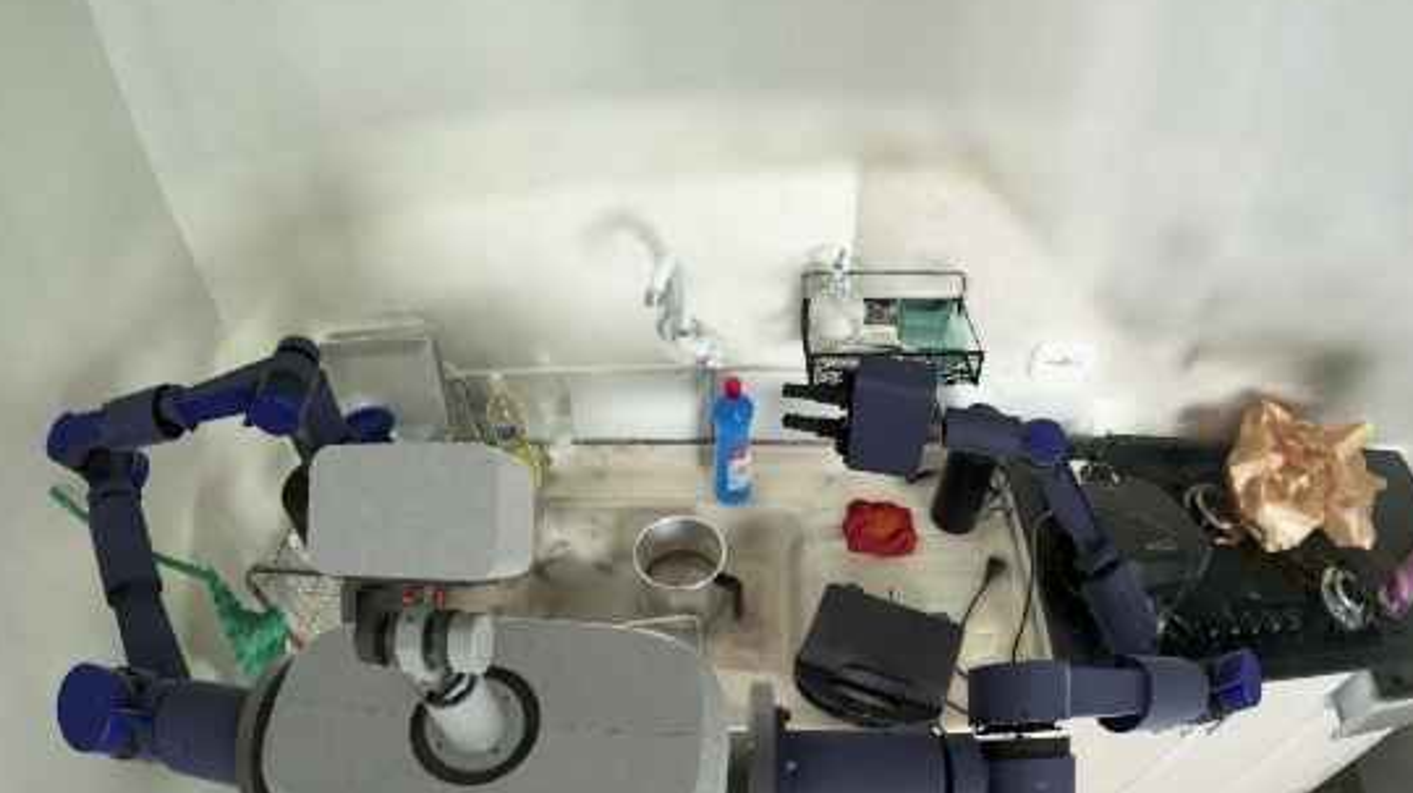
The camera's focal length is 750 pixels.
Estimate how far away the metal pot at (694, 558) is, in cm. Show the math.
Real span ≈ 13.7 cm
Edge pixels: (641, 584), (724, 563)
Apparent span = √((724 − 641)² + (584 − 563)²) = 86 px
Distance from the camera = focal length × real span / apparent span = 750 × 13.7 / 86 = 119.5 cm
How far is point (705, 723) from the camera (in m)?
0.458
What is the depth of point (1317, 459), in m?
0.918
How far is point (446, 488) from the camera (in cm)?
36.3
